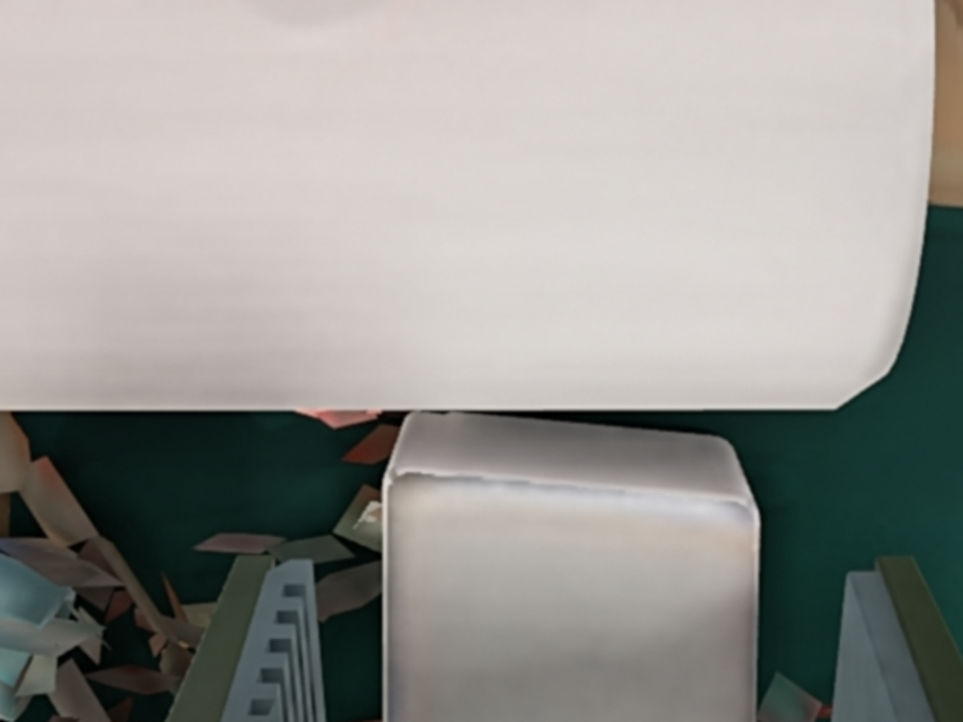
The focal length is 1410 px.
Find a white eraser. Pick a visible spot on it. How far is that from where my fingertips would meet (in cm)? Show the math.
Where the fingertips would meet: pixel (574, 661), depth ≈ 14.1 cm
White eraser: pixel (605, 707), depth ≈ 14.4 cm
Forward = object depth − fingertip depth = 14.4 − 14.1 = 0.3 cm
Right of the fingertips ≈ 0.3 cm
Down from the fingertips ≈ 0.6 cm
Distance = √(forward² + right² + down²) = √(0.3² + 0.3² + 0.6²) = 0.7 cm
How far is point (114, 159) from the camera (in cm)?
11.6
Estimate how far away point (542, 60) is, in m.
0.115
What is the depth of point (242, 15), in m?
0.115
